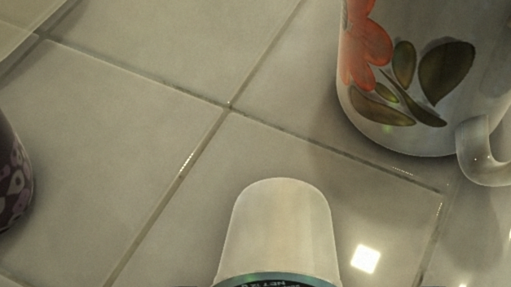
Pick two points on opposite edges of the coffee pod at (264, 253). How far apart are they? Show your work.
Real size: about 4.1 cm
Edges: (225, 240), (339, 278)
Apparent size = sqrt((339 - 225)^2 + (278 - 240)^2) = 120 px
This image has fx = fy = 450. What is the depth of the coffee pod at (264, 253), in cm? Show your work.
Depth = focal length * real size / apparent size = 450 * 4.1 / 120 = 15.4 cm
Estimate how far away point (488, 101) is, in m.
0.175
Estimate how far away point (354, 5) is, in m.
0.163
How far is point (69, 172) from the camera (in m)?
0.204
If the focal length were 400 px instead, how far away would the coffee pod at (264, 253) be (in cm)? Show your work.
Depth = focal length * real size / apparent size = 400 * 4.1 / 120 = 13.7 cm
